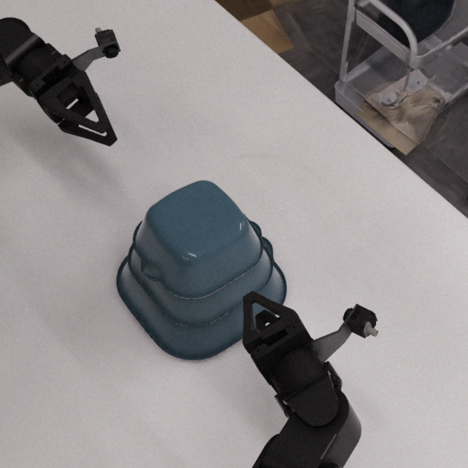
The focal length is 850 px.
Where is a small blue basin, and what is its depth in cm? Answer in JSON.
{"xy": [176, 239], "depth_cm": 107.0}
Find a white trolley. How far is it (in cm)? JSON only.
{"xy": [466, 17], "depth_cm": 224.5}
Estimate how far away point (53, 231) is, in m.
1.27
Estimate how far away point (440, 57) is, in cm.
255.4
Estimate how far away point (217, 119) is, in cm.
141.5
